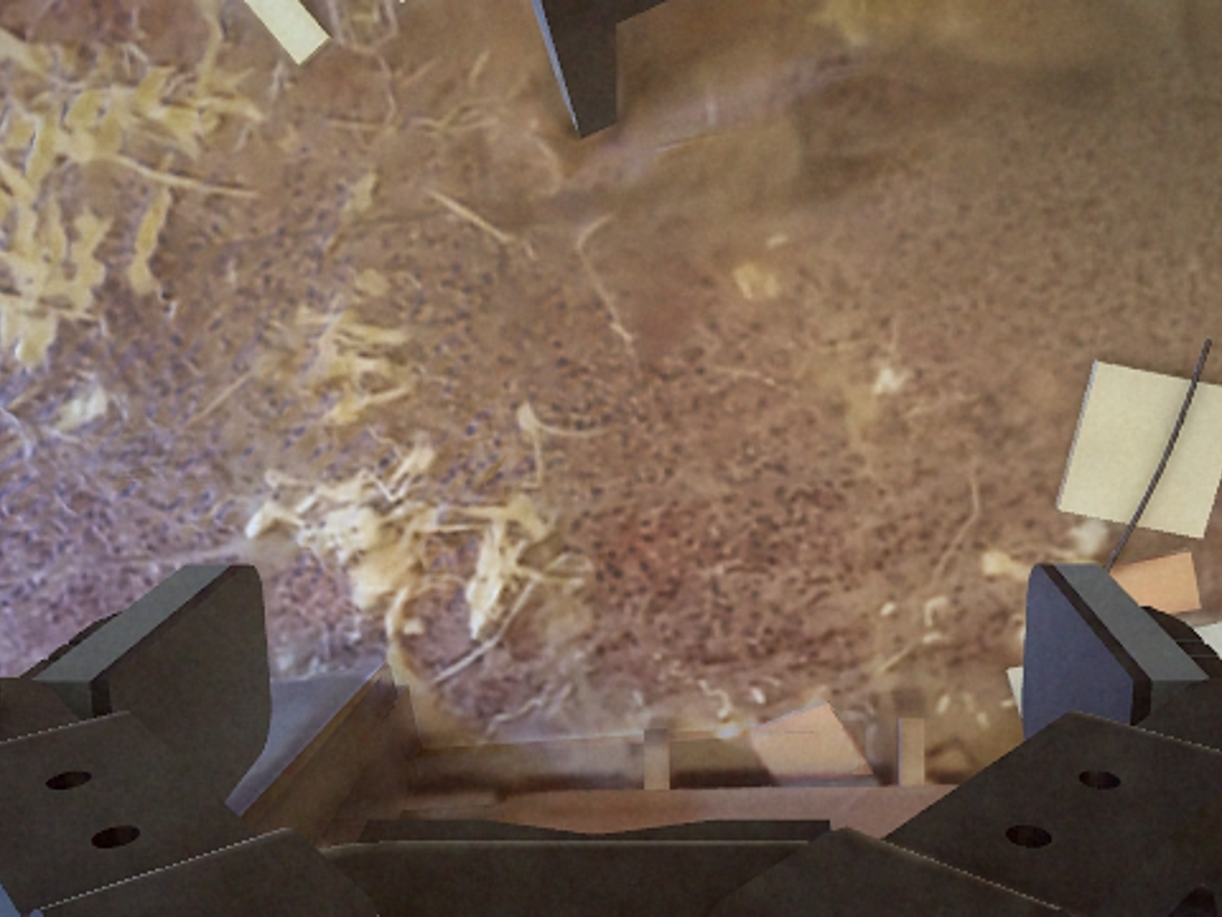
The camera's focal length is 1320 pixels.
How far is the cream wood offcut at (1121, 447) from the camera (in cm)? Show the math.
Actual size ≈ 14.3 cm
Edges: (1102, 519), (1143, 369)
Apparent size = sqrt((1143 - 1102)^2 + (519 - 369)^2) = 156 px
Depth = focal length * actual size / apparent size = 1320 * 14.3 / 156 = 121.0 cm
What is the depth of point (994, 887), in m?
0.063
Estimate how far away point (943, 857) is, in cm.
7.0
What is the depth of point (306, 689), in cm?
121.8
